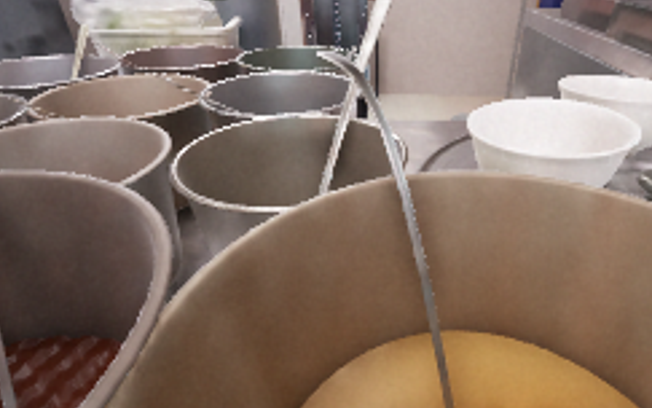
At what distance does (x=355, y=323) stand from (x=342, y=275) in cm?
2.8

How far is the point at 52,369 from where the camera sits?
0.21 m

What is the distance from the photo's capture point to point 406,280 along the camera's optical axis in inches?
7.27

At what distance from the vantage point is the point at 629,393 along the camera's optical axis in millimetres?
153

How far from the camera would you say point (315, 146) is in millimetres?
314

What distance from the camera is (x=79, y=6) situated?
1328 millimetres

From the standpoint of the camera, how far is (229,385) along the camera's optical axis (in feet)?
0.43

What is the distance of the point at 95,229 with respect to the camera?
0.19m

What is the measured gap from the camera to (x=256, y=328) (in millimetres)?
144

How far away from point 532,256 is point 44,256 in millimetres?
222

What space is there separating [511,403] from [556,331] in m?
0.04

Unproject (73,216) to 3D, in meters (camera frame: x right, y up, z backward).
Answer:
(-0.102, -0.007, -0.194)

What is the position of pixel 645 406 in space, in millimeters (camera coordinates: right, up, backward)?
(137, -86, -147)

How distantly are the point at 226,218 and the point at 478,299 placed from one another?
129mm

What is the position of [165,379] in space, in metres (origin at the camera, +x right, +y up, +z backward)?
(-0.037, -0.044, -0.106)

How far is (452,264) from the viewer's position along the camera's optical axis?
0.599 ft
